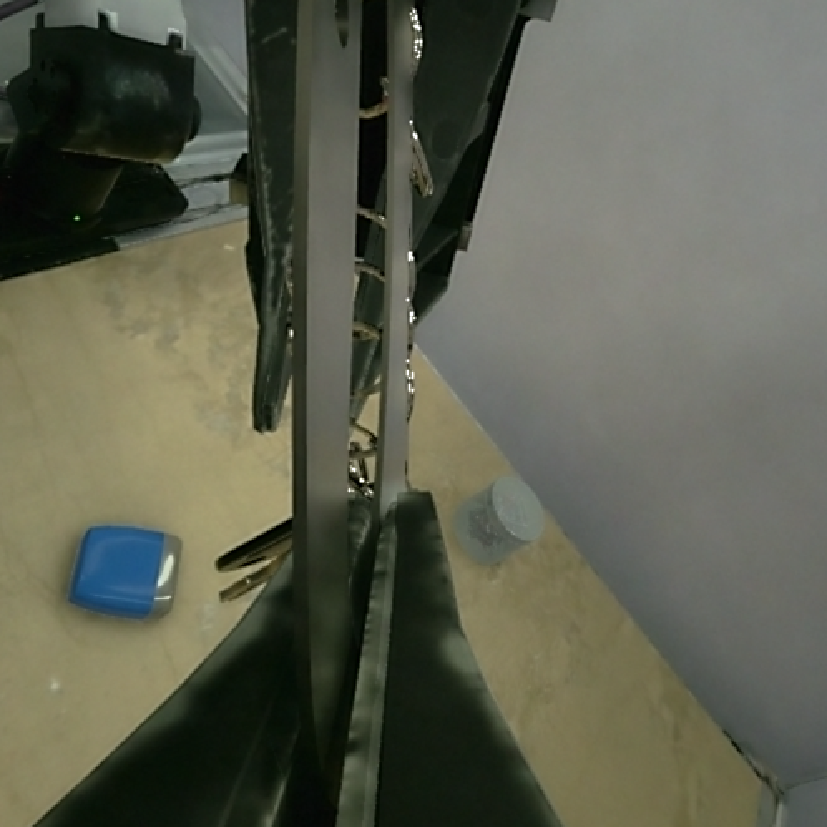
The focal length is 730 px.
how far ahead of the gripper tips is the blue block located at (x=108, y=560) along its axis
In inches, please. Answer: ~10.5 inches
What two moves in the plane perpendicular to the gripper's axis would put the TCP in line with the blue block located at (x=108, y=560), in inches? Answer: left: 7.1 inches, then down: 6.6 inches
